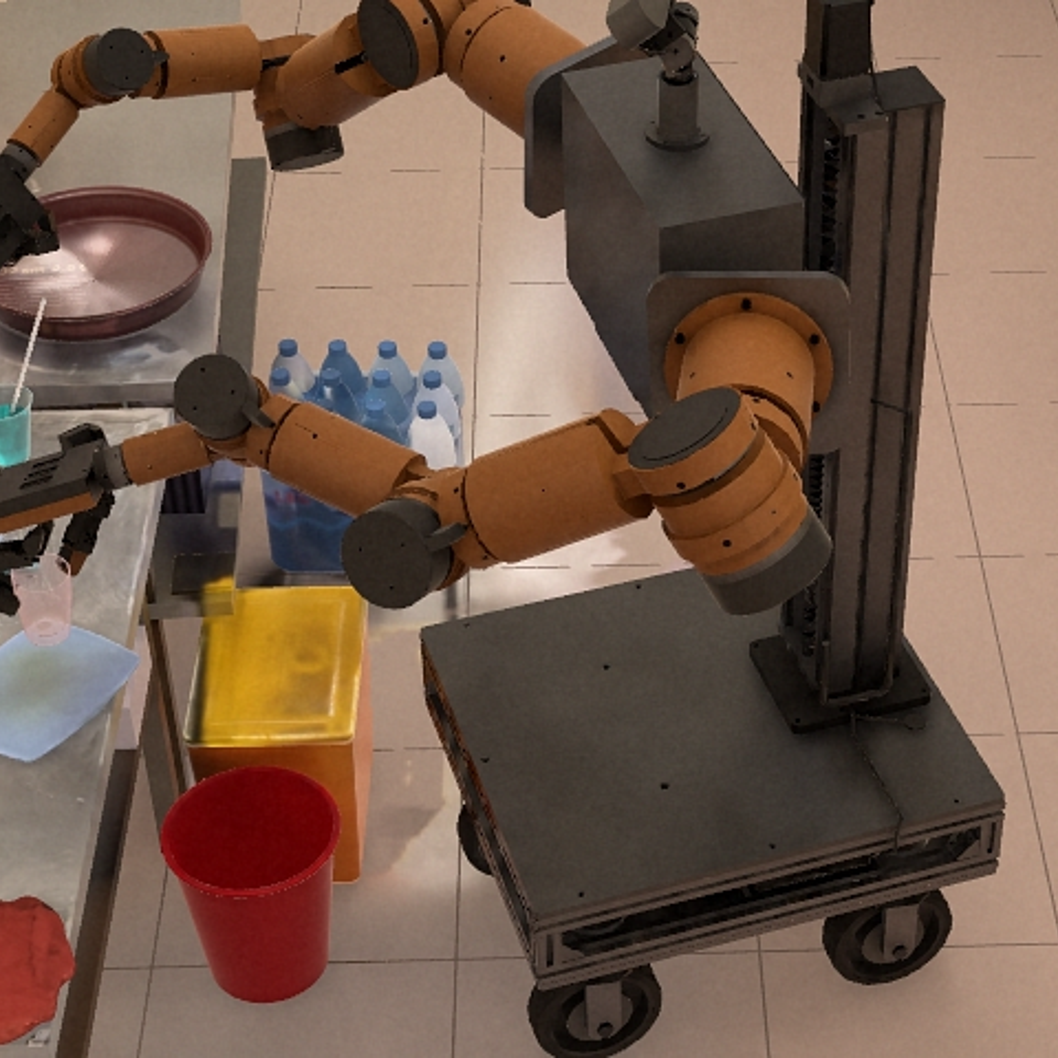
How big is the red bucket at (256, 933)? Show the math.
Actual size ≈ 30.7 cm
Edges: (234, 998), (257, 767)
Apparent size = √((257 − 234)² + (998 − 767)²) = 232 px
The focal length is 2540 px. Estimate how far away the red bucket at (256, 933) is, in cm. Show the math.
Distance = focal length × actual size ÷ apparent size = 2540 × 30.7 ÷ 232 = 336.1 cm
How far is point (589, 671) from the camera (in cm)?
327.1
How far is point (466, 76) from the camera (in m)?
2.98
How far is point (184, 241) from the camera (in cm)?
342.7
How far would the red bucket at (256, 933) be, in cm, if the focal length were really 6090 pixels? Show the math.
Distance = focal length × actual size ÷ apparent size = 6090 × 30.7 ÷ 232 = 805.9 cm
